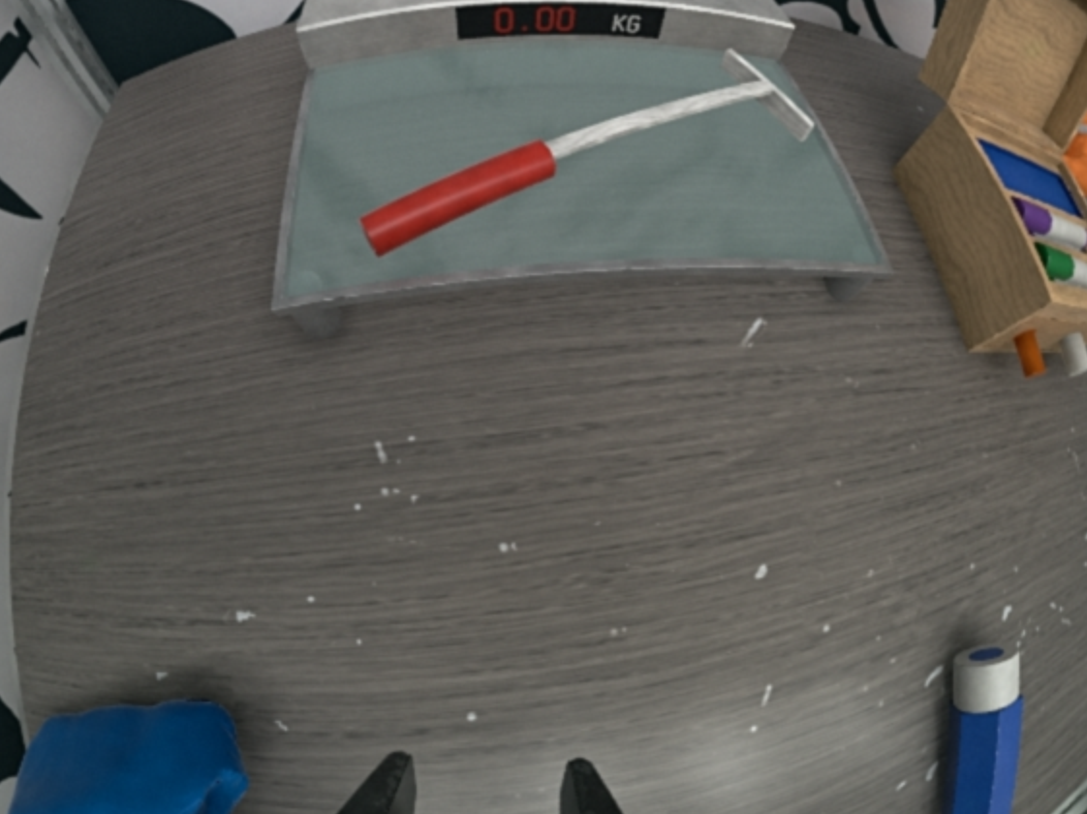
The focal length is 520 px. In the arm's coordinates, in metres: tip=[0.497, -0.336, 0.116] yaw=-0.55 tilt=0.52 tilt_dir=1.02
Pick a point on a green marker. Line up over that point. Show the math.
Green marker: pixel (1066, 268)
Where the gripper would land: (498, 664)
Error right in the picture ≈ 0.331 m
Error up in the picture ≈ 0.191 m
Picture right, in the arm's axes = (cos(yaw), sin(yaw)) = (cos(-0.55), sin(-0.55)) = (0.853, -0.523)
Picture up, in the arm's axes = (-sin(yaw), cos(yaw)) = (0.523, 0.853)
Move = error right · picture right + error up · picture up = 0.331 · (0.853, -0.523) + 0.191 · (0.523, 0.853) = (0.382, -0.010) m
Target = tip + move = (0.497, -0.336) + (0.382, -0.010) = (0.879, -0.346) m
Distance to move = √(0.382² + (-0.010)²) = 0.382 m
Lined up already (within 0.02 m)? 0.382 ≥ 0.02, so no
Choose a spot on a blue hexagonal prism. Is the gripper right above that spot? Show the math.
Blue hexagonal prism: pixel (981, 739)
Where the gripper would land: (498, 664)
Error right in the picture ≈ 0.249 m
Error up in the picture ≈ -0.062 m
Picture right, in the arm's axes = (cos(yaw), sin(yaw)) = (cos(-0.55), sin(-0.55)) = (0.853, -0.523)
Picture up, in the arm's axes = (-sin(yaw), cos(yaw)) = (0.523, 0.853)
Move = error right · picture right + error up · picture up = 0.249 · (0.853, -0.523) + (-0.062) · (0.523, 0.853) = (0.180, -0.183) m
Target = tip + move = (0.497, -0.336) + (0.180, -0.183) = (0.677, -0.519) m
Distance to move = √(0.180² + (-0.183)²) = 0.257 m
Lined up (within 0.02 m)? 0.257 ≥ 0.02, so no
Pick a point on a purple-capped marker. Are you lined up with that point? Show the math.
Purple-capped marker: pixel (1035, 214)
Where the gripper would land: (498, 664)
Error right in the picture ≈ 0.312 m
Error up in the picture ≈ 0.223 m
Picture right, in the arm's axes = (cos(yaw), sin(yaw)) = (cos(-0.55), sin(-0.55)) = (0.853, -0.523)
Picture up, in the arm's axes = (-sin(yaw), cos(yaw)) = (0.523, 0.853)
Move = error right · picture right + error up · picture up = 0.312 · (0.853, -0.523) + 0.223 · (0.523, 0.853) = (0.383, 0.027) m
Target = tip + move = (0.497, -0.336) + (0.383, 0.027) = (0.880, -0.309) m
Distance to move = √(0.383² + 0.027²) = 0.384 m
Lined up (within 0.02 m)? 0.384 ≥ 0.02, so no
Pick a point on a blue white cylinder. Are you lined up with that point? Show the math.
Blue white cylinder: pixel (993, 675)
Where the gripper would land: (498, 664)
Error right in the picture ≈ 0.247 m
Error up in the picture ≈ -0.027 m
Picture right, in the arm's axes = (cos(yaw), sin(yaw)) = (cos(-0.55), sin(-0.55)) = (0.853, -0.523)
Picture up, in the arm's axes = (-sin(yaw), cos(yaw)) = (0.523, 0.853)
Move = error right · picture right + error up · picture up = 0.247 · (0.853, -0.523) + (-0.027) · (0.523, 0.853) = (0.197, -0.152) m
Target = tip + move = (0.497, -0.336) + (0.197, -0.152) = (0.694, -0.488) m
Distance to move = √(0.197² + (-0.152)²) = 0.249 m
Lined up (within 0.02 m)? 0.249 ≥ 0.02, so no
